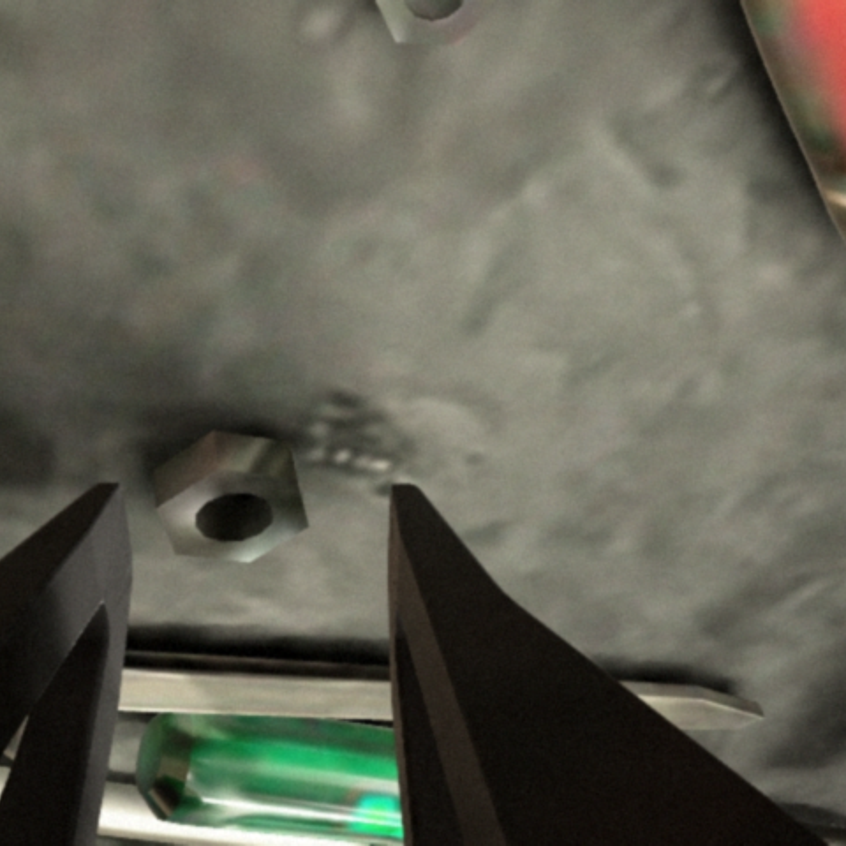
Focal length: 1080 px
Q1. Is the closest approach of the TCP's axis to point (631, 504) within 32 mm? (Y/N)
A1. N

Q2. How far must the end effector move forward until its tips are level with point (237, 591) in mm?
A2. Around 16 mm

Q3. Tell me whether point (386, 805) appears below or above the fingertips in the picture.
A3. Below

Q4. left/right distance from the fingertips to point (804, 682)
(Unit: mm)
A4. Right by 94 mm

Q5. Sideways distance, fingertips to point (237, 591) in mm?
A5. Left by 5 mm

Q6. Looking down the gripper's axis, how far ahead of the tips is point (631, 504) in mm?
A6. Around 17 mm

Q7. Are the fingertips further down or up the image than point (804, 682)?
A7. Up

